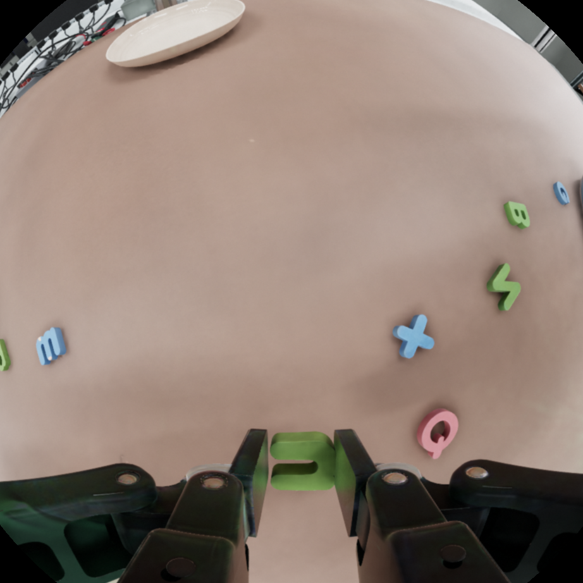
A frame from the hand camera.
distance from camera to the white plate seen at 185,30 - 7.9 inches
the surface at 44,335 distance to camera - 5.7 inches
range to the surface at 59,398 - 5.7 inches
